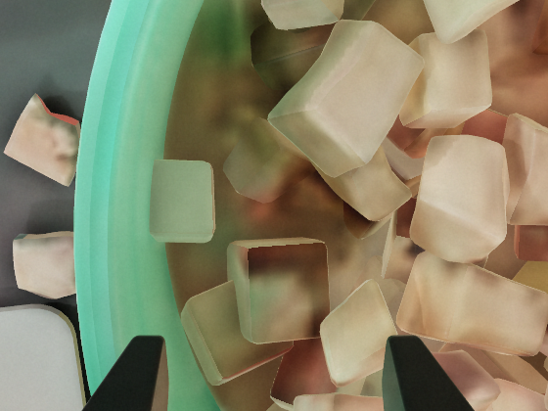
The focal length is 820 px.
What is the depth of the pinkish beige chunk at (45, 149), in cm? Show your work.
Real size ≈ 2.0 cm
Edges: (34, 170), (63, 115)
Size in pixels = √((63 − 34)² + (170 − 115)²) = 62 px
Distance = focal length × real size ÷ size in pixels = 820 × 2.0 ÷ 62 = 26.5 cm
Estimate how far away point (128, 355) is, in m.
0.10
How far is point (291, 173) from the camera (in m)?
0.21
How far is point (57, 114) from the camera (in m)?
0.28
